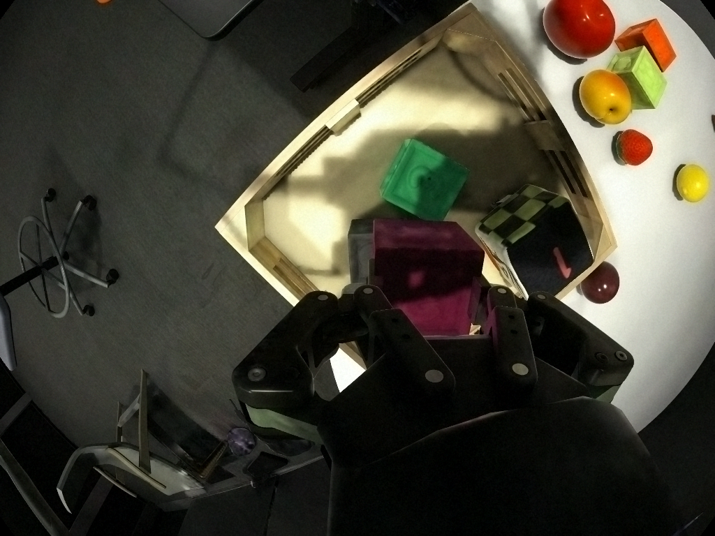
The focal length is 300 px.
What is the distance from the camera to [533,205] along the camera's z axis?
227 mm

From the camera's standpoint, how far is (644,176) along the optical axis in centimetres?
25.3

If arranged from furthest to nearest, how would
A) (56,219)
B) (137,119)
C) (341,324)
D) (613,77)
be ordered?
(56,219), (137,119), (613,77), (341,324)

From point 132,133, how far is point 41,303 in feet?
3.403

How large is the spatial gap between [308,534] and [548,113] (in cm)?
179.0

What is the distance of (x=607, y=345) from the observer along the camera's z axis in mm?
81

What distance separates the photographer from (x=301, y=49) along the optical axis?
819 millimetres

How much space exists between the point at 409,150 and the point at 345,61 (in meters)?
0.863

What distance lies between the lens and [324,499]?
125.4cm

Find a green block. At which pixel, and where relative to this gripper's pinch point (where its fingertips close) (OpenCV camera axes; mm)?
(425, 197), offset (19, -60, 63)

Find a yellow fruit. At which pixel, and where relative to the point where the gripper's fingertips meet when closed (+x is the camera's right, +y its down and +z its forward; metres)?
[608, 101], offset (0.206, -0.163, 0.013)

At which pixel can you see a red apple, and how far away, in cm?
(580, 27), 15.5 cm

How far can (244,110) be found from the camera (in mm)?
904

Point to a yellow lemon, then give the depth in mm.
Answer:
(683,184), 223 mm

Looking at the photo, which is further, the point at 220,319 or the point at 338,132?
the point at 220,319

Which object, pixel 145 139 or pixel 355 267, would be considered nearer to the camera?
pixel 355 267

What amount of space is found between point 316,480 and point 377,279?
1.789 metres

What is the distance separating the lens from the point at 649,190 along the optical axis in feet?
0.846

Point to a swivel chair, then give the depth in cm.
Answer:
[59,257], 82.6 cm

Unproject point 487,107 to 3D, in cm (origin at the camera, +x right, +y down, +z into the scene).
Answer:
(12.5, -15.5, 24.3)

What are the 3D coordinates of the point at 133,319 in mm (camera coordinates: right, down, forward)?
(-1190, 273, 1271)

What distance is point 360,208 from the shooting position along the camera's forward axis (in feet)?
0.942
